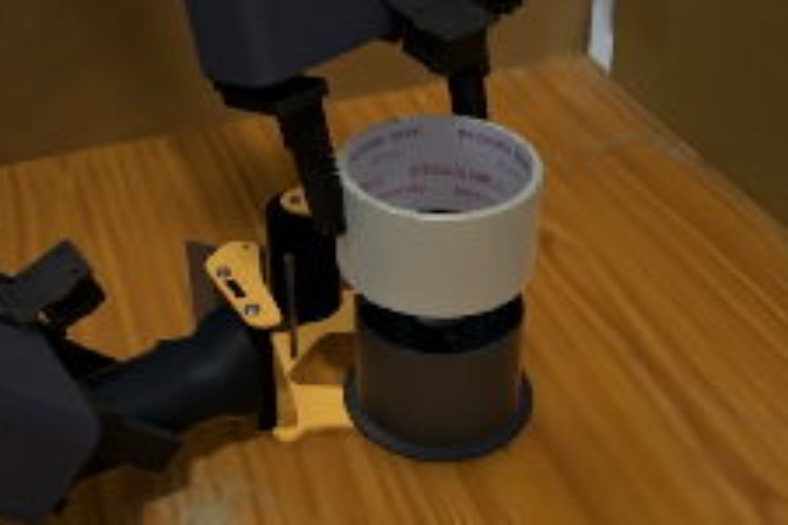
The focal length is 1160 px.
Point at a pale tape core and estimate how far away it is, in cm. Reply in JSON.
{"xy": [436, 162], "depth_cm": 52.1}
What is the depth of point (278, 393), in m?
0.537
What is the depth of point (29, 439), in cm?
39.1
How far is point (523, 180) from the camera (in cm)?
49.0
